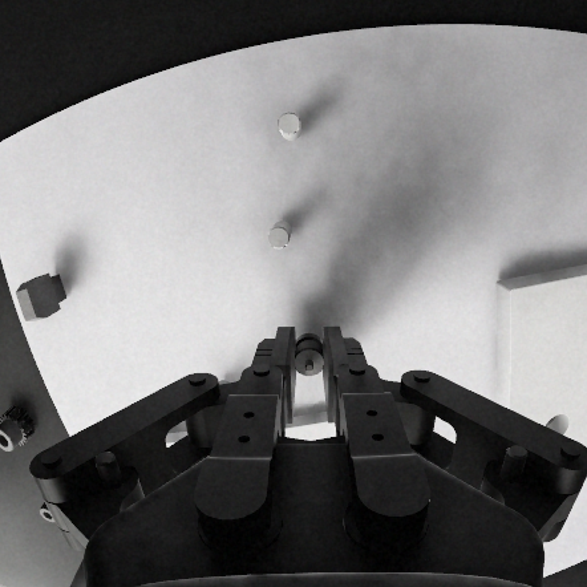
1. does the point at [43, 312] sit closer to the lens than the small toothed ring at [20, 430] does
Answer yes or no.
yes
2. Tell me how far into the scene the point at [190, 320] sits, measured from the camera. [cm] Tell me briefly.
The camera sees the point at [190, 320] at a depth of 16.9 centimeters.
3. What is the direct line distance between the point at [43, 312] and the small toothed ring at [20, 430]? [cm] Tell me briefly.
The point at [43, 312] and the small toothed ring at [20, 430] are 9.8 centimeters apart.
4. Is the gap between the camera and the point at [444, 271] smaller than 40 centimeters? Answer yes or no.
yes
